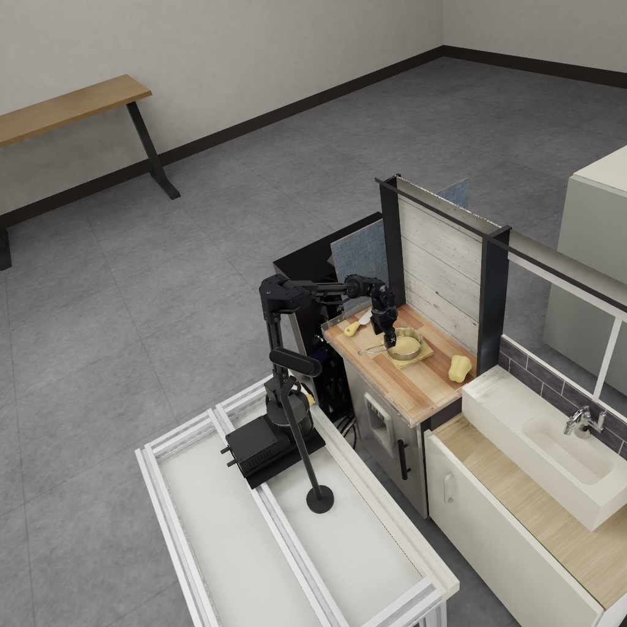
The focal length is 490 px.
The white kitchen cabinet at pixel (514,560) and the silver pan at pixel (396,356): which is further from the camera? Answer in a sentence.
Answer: Ranking the white kitchen cabinet at pixel (514,560) and the silver pan at pixel (396,356) by depth, the farther comes out as the silver pan.
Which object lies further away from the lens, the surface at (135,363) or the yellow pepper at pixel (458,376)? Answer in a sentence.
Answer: Checking the surface at (135,363) against the yellow pepper at pixel (458,376), the farther from the camera turns out to be the surface at (135,363).
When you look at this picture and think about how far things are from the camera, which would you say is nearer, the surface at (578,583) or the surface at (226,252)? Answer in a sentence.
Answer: Looking at the surface at (578,583) and the surface at (226,252), what sits nearer the lens is the surface at (578,583).
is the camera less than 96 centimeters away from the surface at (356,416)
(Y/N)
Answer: N
